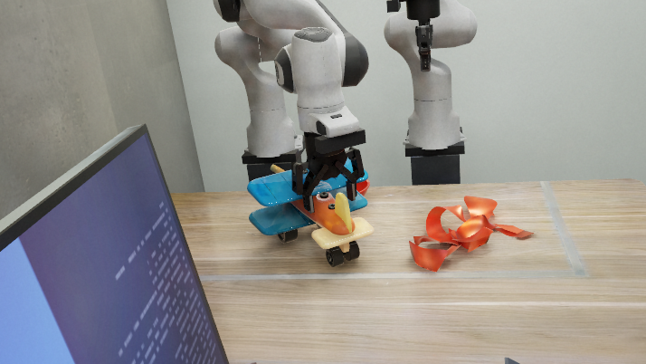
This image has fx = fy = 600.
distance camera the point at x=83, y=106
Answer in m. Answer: 1.796 m.
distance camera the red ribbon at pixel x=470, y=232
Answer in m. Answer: 1.211 m.
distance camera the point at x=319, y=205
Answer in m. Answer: 1.174 m.
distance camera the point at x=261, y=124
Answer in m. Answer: 1.819 m.
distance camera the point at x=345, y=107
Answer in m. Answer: 1.104 m.
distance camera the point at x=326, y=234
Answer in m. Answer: 1.133 m.
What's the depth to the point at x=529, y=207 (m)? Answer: 1.334 m.
